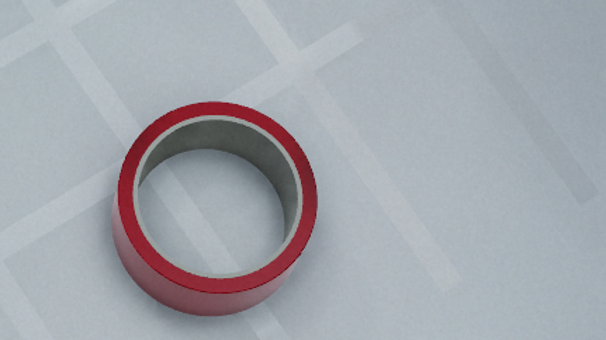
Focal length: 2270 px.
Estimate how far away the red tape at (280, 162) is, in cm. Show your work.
Actual size ≈ 10.3 cm
Edge pixels: (163, 304), (260, 112)
Size in the image = sqrt((260 - 163)^2 + (304 - 112)^2) = 215 px
Depth = focal length * actual size / size in the image = 2270 * 10.3 / 215 = 108.7 cm
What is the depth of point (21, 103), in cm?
113.1
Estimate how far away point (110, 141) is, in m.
1.13
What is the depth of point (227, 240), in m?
1.12
